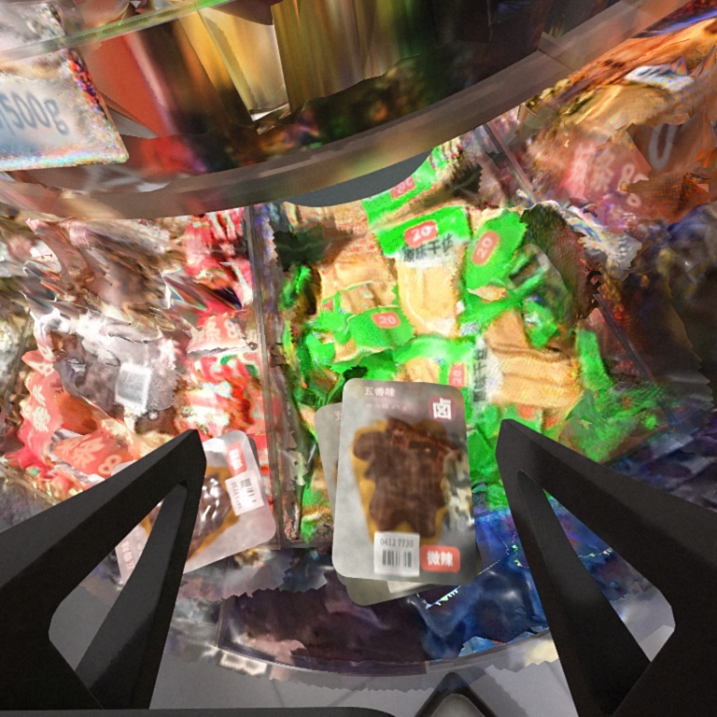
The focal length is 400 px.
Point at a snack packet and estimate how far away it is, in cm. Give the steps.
Location: (396, 527)
Edges: (403, 581), (416, 382)
Size in pixels = sqrt((416 - 403)^2 + (581 - 382)^2) = 199 px
Real size: about 11.1 cm
Distance from the camera = focal length * real size / size in pixels = 400 * 11.1 / 199 = 22.3 cm
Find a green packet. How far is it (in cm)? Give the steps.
Location: (394, 331)
Edges: (334, 349), (410, 319)
Size in pixels = sqrt((410 - 334)^2 + (349 - 319)^2) = 82 px
Real size: about 6.2 cm
Distance from the camera = focal length * real size / size in pixels = 400 * 6.2 / 82 = 30.2 cm
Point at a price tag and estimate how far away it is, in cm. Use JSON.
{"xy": [74, 119], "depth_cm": 14.3}
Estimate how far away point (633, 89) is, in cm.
21.0
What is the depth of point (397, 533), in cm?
21.6
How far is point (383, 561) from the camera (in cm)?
21.1
